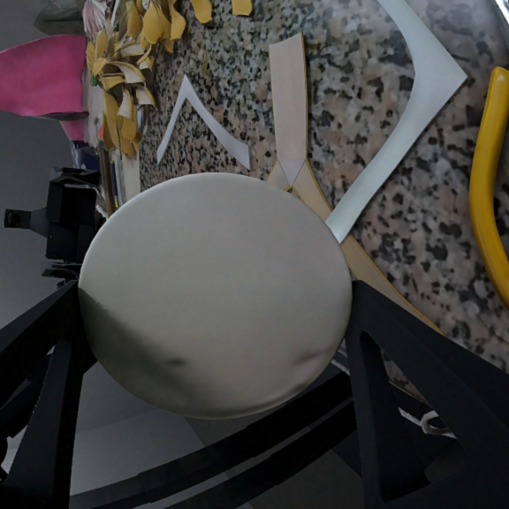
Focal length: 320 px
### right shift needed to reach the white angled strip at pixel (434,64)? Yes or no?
yes

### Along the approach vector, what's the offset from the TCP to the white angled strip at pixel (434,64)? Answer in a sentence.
The forward distance from the fingertips along the gripper's axis to the white angled strip at pixel (434,64) is 6.6 cm.

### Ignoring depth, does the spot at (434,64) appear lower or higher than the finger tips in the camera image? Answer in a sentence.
In the camera image, the spot at (434,64) appears higher than the finger tips.

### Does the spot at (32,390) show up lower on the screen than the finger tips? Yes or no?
Yes.

